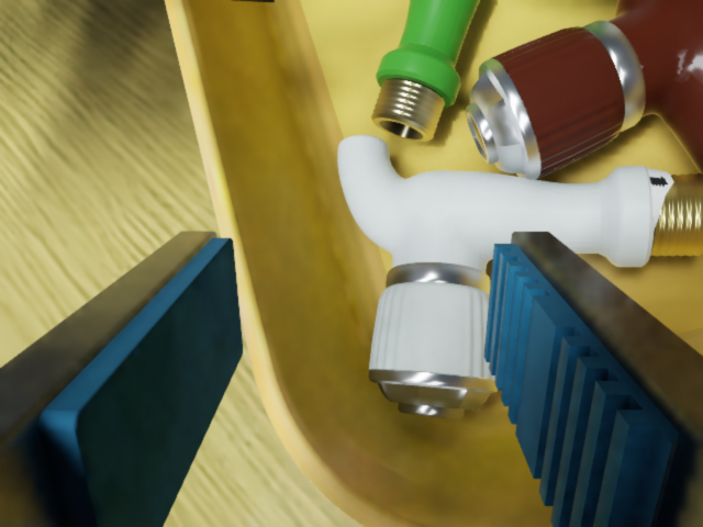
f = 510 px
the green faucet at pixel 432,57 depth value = 14.8 cm
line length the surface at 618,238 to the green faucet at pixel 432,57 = 7.2 cm
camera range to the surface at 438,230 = 13.7 cm
